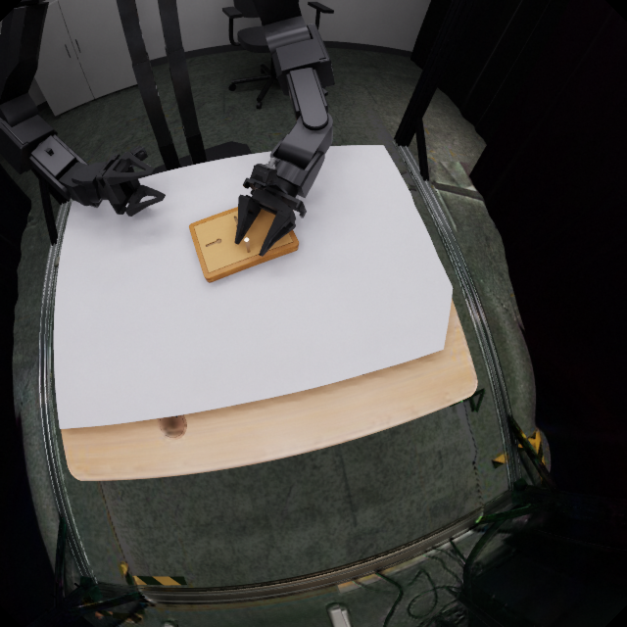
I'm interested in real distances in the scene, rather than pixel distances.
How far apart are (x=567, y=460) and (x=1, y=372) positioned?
9.877ft

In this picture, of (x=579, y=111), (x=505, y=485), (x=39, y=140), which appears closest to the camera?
(x=39, y=140)

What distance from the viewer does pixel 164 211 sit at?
1.684ft

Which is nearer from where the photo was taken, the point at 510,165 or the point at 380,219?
the point at 380,219

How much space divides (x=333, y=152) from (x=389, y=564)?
4.933 ft

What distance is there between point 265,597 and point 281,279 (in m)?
1.289

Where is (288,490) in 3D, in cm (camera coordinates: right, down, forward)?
(-9.9, 70.0, 102.1)

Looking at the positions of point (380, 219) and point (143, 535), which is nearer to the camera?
point (380, 219)

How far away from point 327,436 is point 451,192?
67.51 inches

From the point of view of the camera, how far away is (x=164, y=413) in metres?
0.406

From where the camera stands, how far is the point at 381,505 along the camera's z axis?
1.035 meters

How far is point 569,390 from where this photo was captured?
102.5cm

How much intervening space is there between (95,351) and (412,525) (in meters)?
1.333

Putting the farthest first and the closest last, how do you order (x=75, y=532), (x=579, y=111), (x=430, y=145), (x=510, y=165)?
(x=430, y=145) > (x=510, y=165) > (x=75, y=532) > (x=579, y=111)

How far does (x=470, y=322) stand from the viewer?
1336 mm

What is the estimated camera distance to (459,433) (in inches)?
45.75

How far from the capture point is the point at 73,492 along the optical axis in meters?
0.860

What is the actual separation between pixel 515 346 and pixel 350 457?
1.057 meters

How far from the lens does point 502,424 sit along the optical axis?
116.2 centimetres

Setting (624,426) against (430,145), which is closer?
(624,426)

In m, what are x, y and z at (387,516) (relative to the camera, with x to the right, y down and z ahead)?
(0.314, 0.863, 1.019)

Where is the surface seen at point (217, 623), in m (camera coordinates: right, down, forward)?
(-0.435, 1.414, 0.753)

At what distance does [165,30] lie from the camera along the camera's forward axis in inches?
16.02
